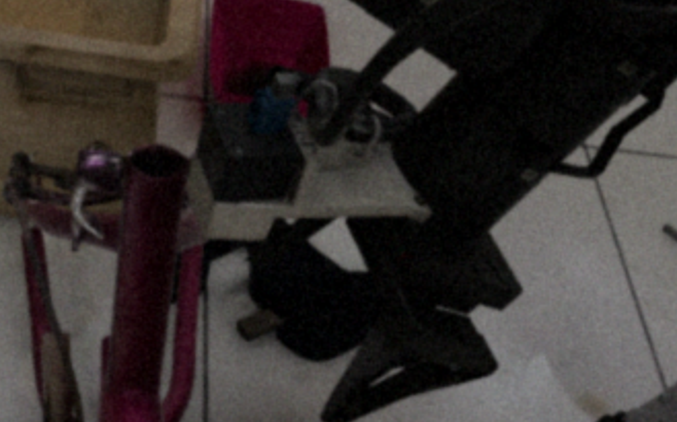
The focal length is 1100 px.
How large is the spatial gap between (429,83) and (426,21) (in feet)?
2.943

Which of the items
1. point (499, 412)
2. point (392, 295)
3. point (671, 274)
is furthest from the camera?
point (671, 274)

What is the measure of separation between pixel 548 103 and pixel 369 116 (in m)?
0.069

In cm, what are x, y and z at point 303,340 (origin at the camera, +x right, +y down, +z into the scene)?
(-2.9, 10.7, 90.8)

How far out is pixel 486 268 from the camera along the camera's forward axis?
1.512 feet

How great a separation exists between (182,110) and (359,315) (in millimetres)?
299

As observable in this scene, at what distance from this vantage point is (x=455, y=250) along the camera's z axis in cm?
45.2

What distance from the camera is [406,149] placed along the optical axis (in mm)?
457

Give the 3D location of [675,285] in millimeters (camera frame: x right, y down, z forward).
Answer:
(330, 72, 1071)

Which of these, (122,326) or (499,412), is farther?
(499,412)

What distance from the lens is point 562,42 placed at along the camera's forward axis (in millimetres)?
417

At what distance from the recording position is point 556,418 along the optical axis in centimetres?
92.2

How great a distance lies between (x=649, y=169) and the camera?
1191 millimetres

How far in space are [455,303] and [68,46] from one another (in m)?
0.445

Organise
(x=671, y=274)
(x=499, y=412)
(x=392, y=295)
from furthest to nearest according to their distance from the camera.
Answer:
(x=671, y=274) > (x=499, y=412) > (x=392, y=295)

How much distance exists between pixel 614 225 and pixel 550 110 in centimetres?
71.7

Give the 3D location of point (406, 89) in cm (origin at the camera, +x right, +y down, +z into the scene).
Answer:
(7.4, -13.1, 119.5)

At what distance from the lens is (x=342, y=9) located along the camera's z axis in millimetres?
1275

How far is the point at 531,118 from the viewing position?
16.87 inches

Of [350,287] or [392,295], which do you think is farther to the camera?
[350,287]

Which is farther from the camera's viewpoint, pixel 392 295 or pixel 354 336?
pixel 354 336

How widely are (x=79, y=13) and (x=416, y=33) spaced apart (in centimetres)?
89.2

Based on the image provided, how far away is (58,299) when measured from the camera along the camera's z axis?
898mm
